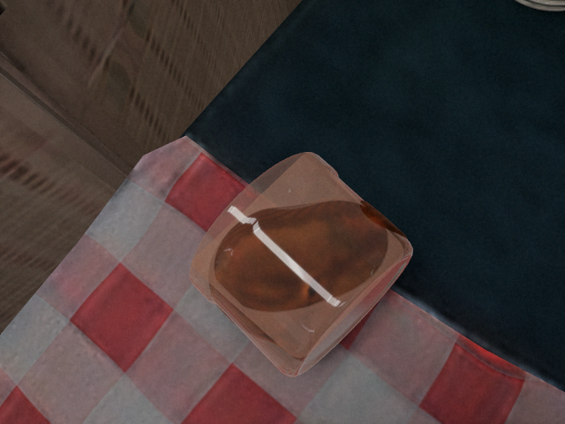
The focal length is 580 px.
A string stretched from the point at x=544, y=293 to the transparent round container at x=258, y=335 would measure 151 millimetres.
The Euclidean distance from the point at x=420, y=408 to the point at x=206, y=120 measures 197 millimetres.
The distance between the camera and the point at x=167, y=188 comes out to 334 millimetres.
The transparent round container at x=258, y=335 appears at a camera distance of 241 millimetres.
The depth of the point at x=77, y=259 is 326 millimetres.
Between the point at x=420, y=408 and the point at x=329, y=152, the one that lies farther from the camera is the point at x=329, y=152.
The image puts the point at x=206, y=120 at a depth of 345 millimetres.
